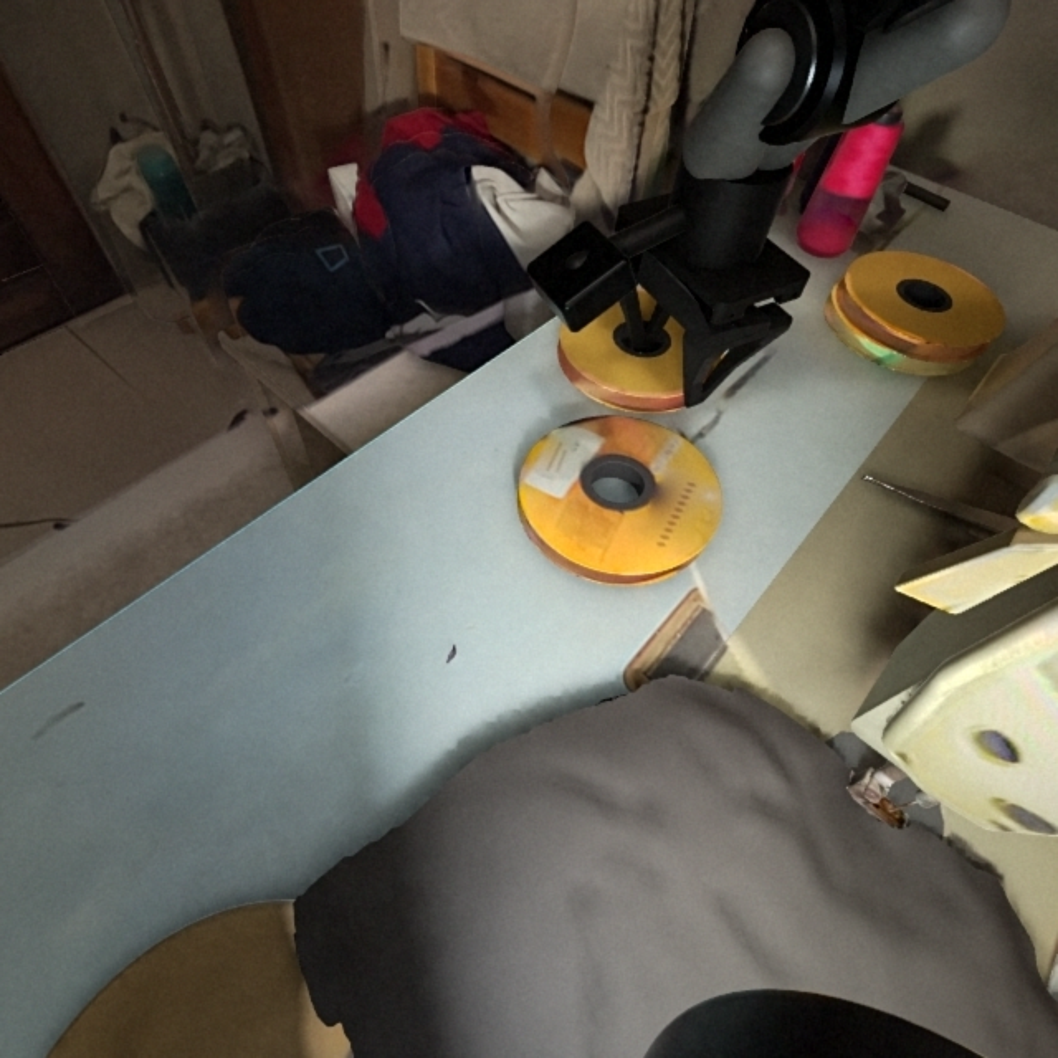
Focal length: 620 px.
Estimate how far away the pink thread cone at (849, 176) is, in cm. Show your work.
True size ≈ 4.4 cm
Opposite edges: (826, 165), (876, 189)
Size in pixels = √((876 - 826)² + (189 - 165)²) = 55 px
Depth = focal length × true size / size in pixels = 620 × 4.4 / 55 = 49.6 cm
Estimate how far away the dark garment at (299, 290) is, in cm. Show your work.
True size ≈ 22.4 cm
Opposite edges: (273, 223), (329, 365)
Size in pixels = √((329 - 273)² + (365 - 223)²) = 153 px
Depth = focal length × true size / size in pixels = 620 × 22.4 / 153 = 90.8 cm
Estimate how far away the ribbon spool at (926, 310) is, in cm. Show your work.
True size ≈ 11.6 cm
Opposite edges: (846, 270), (990, 342)
Size in pixels = √((990 - 846)² + (342 - 270)²) = 161 px
Depth = focal length × true size / size in pixels = 620 × 11.6 / 161 = 44.7 cm
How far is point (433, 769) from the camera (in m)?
0.29
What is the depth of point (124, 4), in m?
1.26
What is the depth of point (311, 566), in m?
0.34
